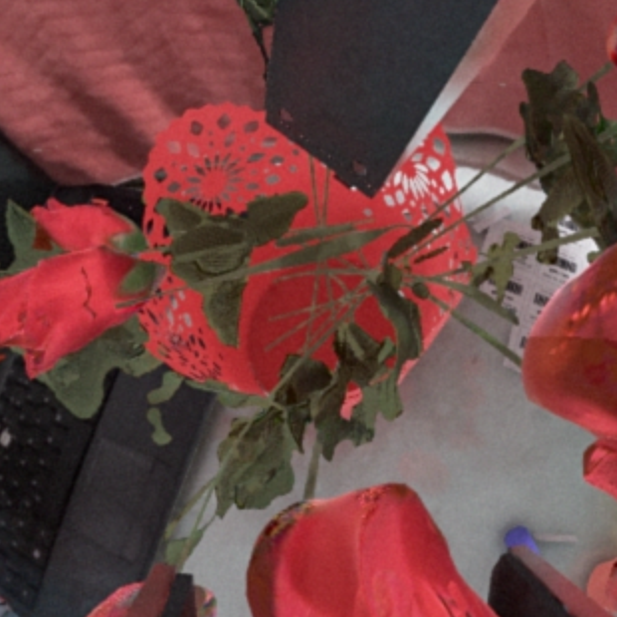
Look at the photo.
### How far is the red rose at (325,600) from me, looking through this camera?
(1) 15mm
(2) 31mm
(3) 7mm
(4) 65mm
4

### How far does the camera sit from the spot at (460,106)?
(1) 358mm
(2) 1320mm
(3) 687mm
1

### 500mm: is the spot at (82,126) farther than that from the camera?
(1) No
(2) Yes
1

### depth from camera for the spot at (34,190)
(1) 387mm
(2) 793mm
1

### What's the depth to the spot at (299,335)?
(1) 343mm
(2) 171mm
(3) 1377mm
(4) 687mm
1

